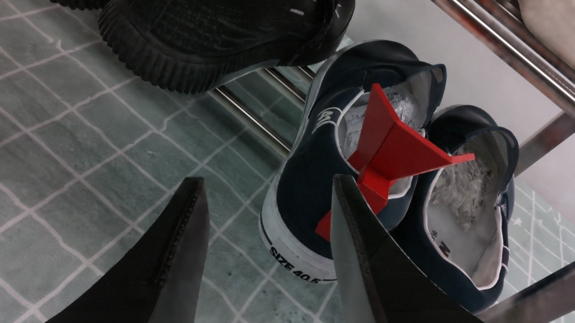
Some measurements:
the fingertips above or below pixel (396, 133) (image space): Below.
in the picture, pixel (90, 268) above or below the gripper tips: Below.
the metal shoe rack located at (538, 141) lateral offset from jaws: Right 23.5 centimetres.
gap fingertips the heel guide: 7.8 centimetres.
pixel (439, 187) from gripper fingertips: 20.9 centimetres.
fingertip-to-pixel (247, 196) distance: 23.0 centimetres.
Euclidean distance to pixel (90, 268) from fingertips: 18.2 centimetres.
